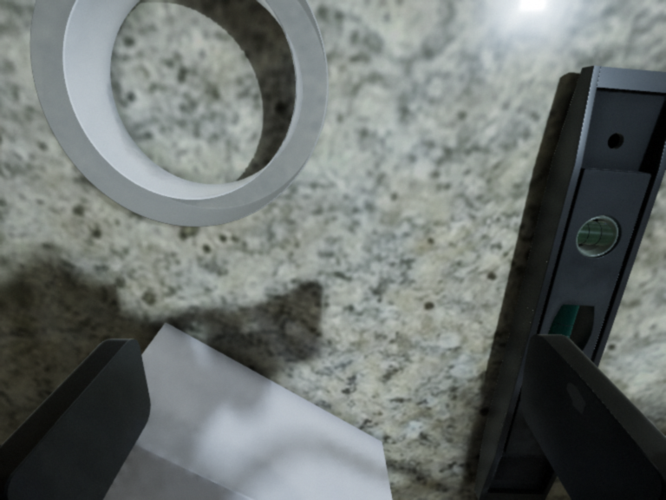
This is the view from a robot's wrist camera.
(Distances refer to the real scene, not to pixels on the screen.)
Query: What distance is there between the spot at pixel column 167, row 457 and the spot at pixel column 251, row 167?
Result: Around 11.6cm
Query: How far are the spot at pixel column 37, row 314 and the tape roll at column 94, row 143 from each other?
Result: Around 10.7cm
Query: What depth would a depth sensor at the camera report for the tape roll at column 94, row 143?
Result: Around 14.0cm
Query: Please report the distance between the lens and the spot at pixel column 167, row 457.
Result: Around 14.0cm
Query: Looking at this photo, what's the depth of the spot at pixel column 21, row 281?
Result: Around 18.9cm
